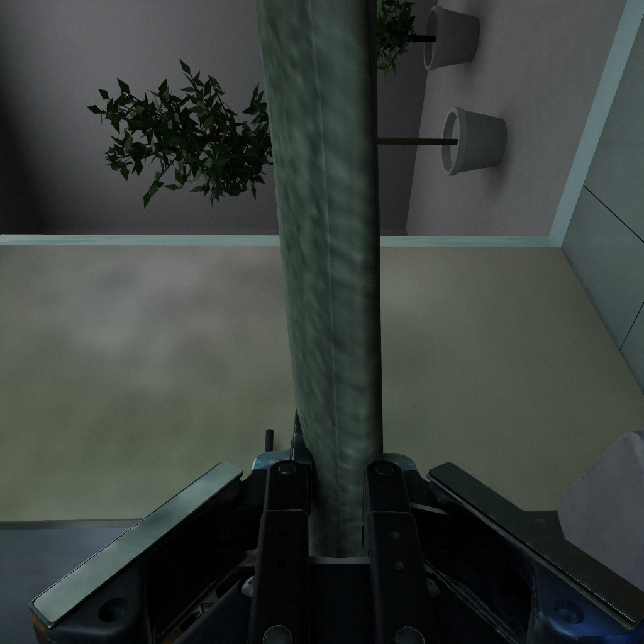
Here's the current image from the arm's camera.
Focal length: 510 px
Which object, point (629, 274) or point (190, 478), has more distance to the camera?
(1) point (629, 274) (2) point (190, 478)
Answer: (1)
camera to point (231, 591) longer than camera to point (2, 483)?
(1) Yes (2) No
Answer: (2)
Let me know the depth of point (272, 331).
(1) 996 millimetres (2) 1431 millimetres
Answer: (2)
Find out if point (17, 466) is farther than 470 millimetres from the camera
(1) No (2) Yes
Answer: (2)
